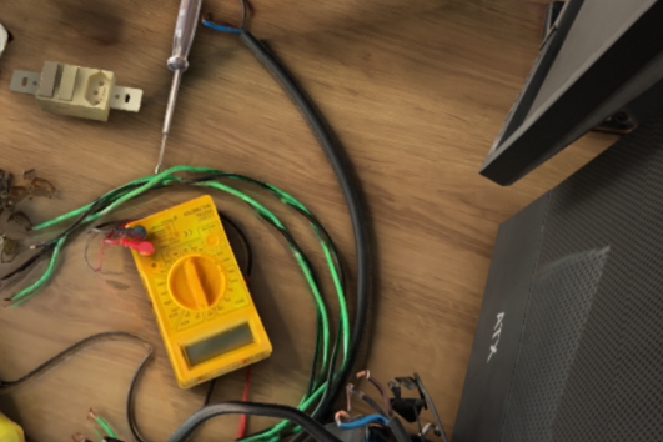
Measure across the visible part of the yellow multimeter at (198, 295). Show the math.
Physical size: about 12.8 cm
Opposite edges: (165, 209), (227, 371)
Apparent size = sqrt((227 - 165)^2 + (371 - 209)^2) = 173 px
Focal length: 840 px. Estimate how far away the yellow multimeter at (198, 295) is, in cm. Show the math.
Distance from the camera = focal length * physical size / apparent size = 840 * 12.8 / 173 = 62.2 cm
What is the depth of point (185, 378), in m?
0.59
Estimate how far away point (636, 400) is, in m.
0.36
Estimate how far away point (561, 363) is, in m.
0.45
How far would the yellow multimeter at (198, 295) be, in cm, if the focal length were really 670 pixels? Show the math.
Distance from the camera = focal length * physical size / apparent size = 670 * 12.8 / 173 = 49.6 cm
